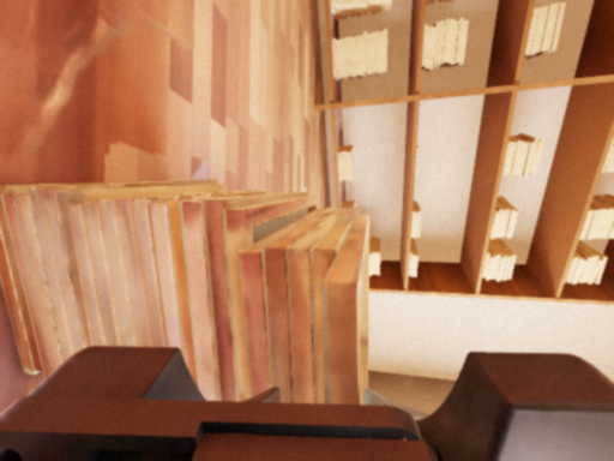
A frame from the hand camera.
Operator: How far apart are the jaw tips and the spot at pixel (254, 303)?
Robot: 60 mm
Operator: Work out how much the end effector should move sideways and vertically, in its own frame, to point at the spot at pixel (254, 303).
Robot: left by 39 mm / up by 37 mm
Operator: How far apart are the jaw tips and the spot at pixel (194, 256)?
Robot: 107 mm
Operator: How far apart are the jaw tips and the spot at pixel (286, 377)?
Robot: 27 mm
